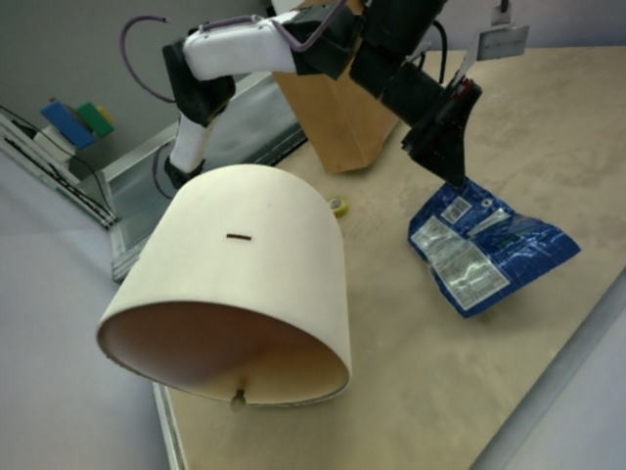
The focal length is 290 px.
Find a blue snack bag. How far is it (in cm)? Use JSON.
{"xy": [481, 249], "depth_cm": 33.4}
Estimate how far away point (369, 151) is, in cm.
59.2
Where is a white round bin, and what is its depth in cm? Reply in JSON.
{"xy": [211, 305], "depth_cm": 20.4}
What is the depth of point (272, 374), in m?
0.254
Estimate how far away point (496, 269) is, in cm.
31.5
